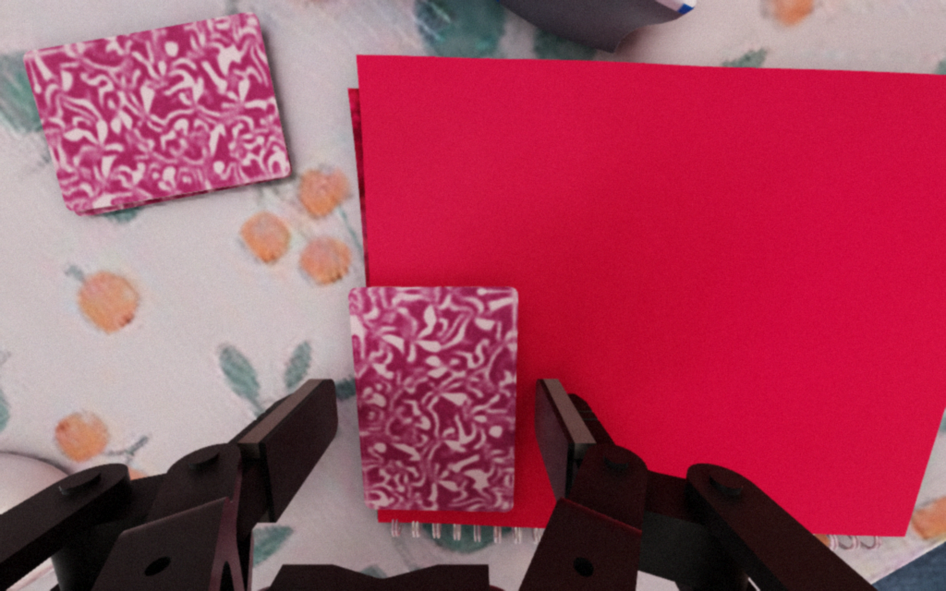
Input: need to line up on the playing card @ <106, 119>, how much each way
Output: Left: 4.8 inches, up: 3.9 inches
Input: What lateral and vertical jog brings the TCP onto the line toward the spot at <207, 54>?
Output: Left: 3.2 inches, up: 4.8 inches
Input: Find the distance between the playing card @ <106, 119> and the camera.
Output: About 4.7 inches
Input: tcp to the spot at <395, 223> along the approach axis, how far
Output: About 0.2 inches
